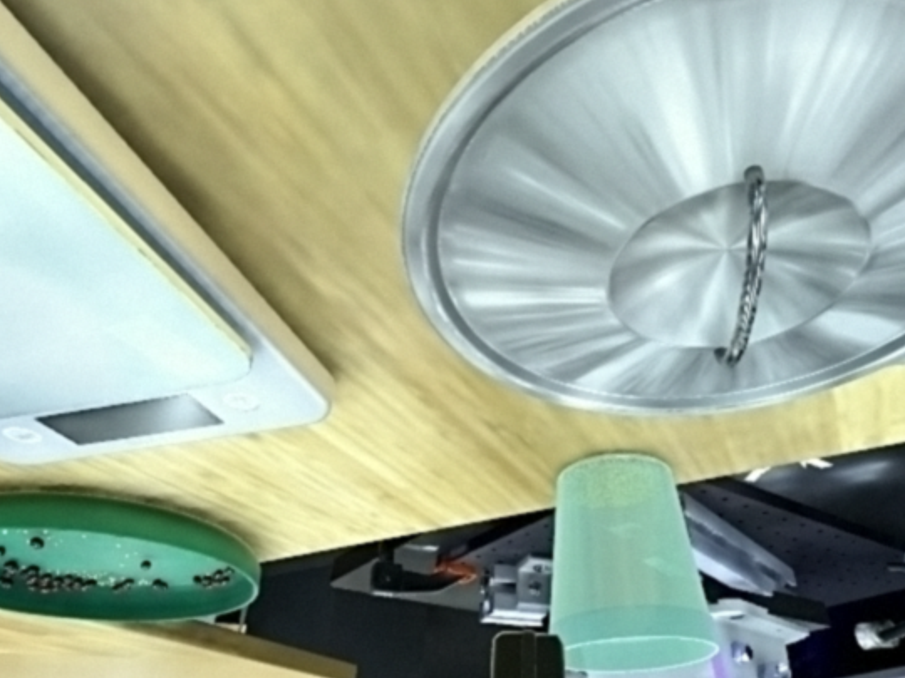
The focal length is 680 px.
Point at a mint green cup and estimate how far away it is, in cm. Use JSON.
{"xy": [652, 613], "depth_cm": 27.8}
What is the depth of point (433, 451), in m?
0.323
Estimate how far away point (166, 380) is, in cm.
21.5
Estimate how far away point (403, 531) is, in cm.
40.8
